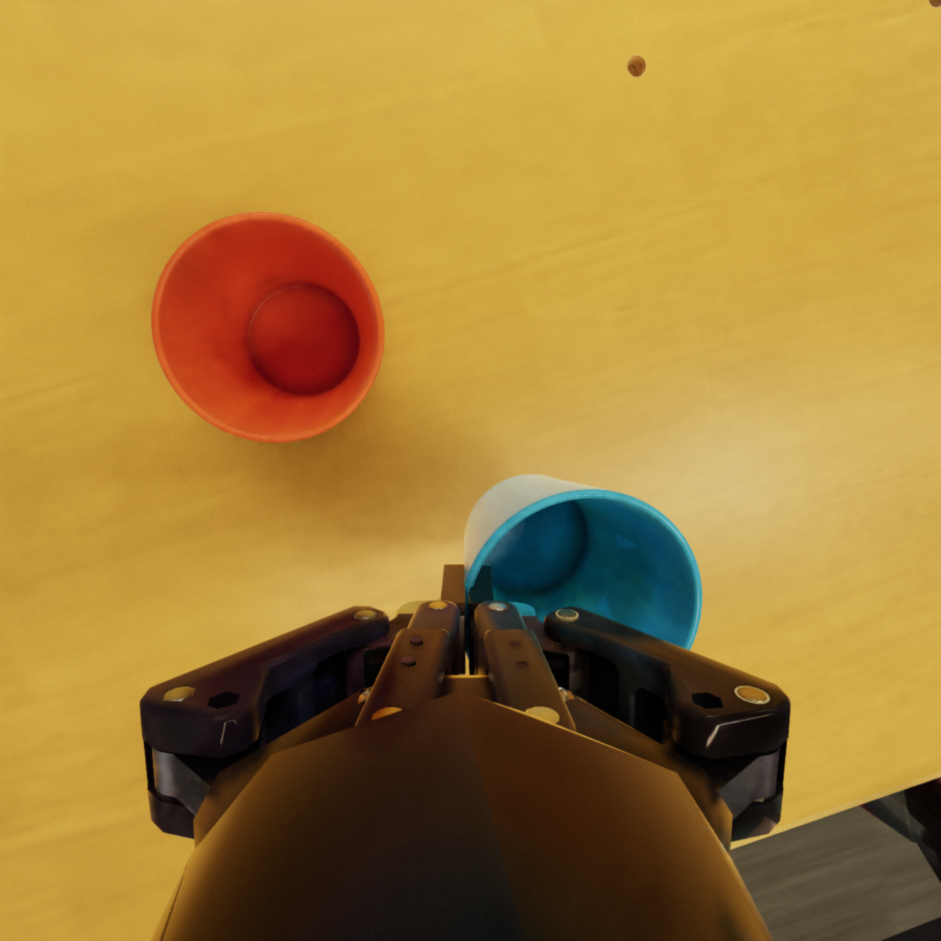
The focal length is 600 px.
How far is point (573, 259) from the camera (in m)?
0.299
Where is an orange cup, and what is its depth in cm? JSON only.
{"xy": [274, 331], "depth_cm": 28.2}
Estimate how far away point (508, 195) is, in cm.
29.0
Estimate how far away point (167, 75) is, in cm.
26.2
